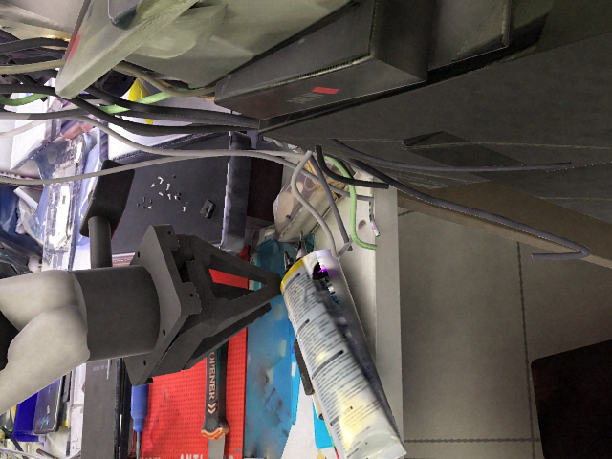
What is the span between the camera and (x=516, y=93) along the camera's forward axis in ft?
1.094

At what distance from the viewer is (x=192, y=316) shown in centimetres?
46.6

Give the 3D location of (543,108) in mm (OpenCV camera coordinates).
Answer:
(110, -56, 349)

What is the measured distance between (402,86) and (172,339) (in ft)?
0.731

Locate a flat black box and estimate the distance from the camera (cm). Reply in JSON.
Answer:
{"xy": [275, 88], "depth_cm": 36.1}

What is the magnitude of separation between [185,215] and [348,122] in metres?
0.241

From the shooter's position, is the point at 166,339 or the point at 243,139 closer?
the point at 166,339

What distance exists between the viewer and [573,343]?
122.1 cm

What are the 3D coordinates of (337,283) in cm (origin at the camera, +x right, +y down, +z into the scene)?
(2.0, 3.5, 49.3)

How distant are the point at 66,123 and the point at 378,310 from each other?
17.59 inches

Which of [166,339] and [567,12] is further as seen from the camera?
[166,339]

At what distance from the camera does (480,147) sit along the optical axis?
0.417 metres

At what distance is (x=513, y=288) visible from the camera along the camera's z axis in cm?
133.2

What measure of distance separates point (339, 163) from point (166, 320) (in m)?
0.148

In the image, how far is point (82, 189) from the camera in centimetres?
74.7

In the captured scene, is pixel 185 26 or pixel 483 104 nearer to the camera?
pixel 185 26

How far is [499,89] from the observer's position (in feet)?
1.087

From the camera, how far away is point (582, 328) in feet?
3.979

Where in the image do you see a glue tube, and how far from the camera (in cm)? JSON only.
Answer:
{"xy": [320, 320], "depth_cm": 48.4}
